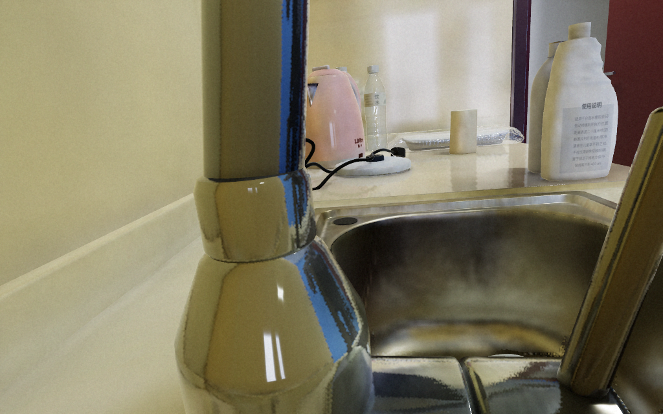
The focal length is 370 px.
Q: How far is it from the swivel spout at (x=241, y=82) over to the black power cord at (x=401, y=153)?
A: 33.2in.
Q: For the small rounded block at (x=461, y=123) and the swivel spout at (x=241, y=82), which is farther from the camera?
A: The small rounded block.
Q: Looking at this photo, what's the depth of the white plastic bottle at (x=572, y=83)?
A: 19.4in.
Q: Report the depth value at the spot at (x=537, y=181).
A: 21.3in.
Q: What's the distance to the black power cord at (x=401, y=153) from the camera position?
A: 34.6in.
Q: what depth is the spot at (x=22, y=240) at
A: 9.4in.
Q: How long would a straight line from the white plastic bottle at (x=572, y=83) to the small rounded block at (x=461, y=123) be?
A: 14.6in.
